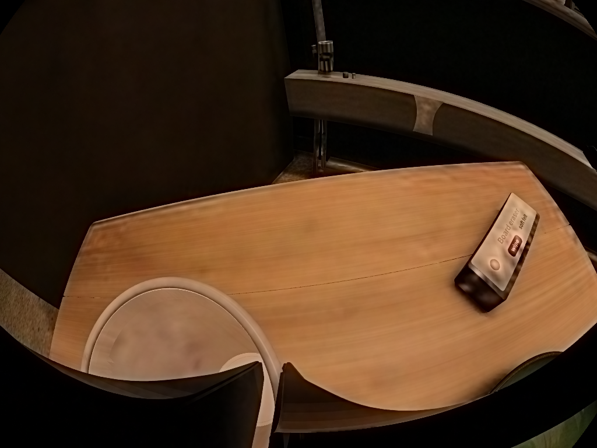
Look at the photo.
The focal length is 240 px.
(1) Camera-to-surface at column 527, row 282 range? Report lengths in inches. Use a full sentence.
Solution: The distance between the camera and the surface at column 527, row 282 comes out to 7.1 in.
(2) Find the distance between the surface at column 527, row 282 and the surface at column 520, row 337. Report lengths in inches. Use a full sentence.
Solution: The direct distance between the surface at column 527, row 282 and the surface at column 520, row 337 works out to 2.7 in.
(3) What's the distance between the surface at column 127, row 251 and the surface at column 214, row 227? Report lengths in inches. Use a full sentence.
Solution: Between the surface at column 127, row 251 and the surface at column 214, row 227, the distance is 5.4 in.
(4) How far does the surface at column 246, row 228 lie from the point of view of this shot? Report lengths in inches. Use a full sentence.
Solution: The camera is separated from the surface at column 246, row 228 by 10.8 in.
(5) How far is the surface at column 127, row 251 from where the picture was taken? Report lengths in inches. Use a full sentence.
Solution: The depth of the surface at column 127, row 251 is 10.8 in.
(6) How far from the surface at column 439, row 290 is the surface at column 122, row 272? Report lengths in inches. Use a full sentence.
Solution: The Euclidean distance from the surface at column 122, row 272 to the surface at column 439, row 290 measures 14.4 in.
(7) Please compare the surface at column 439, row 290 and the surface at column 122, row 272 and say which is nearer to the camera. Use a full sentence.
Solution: Checking the surface at column 439, row 290 against the surface at column 122, row 272, the one with less depth is the surface at column 439, row 290.
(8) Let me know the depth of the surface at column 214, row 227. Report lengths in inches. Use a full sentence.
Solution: Measured from the camera, the surface at column 214, row 227 is 11.1 in away.
